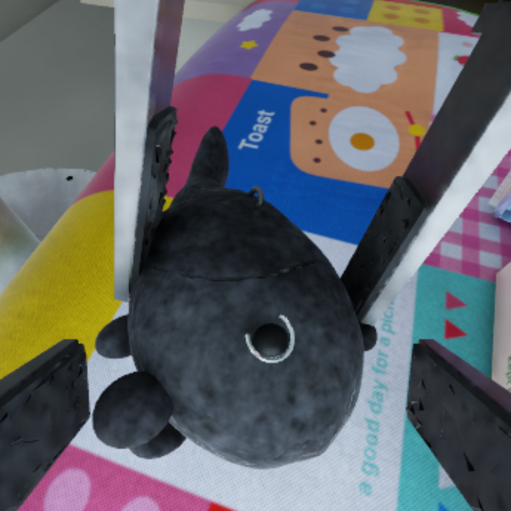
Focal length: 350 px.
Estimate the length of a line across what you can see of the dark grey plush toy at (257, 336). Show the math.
Actual span ≈ 6.5 cm
Endpoints: (140, 274), (359, 391)
Span in pixels = sqrt((359 - 140)^2 + (391 - 274)^2) = 248 px
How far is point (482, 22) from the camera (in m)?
0.08
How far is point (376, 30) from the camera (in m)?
0.46
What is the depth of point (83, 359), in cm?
9.2
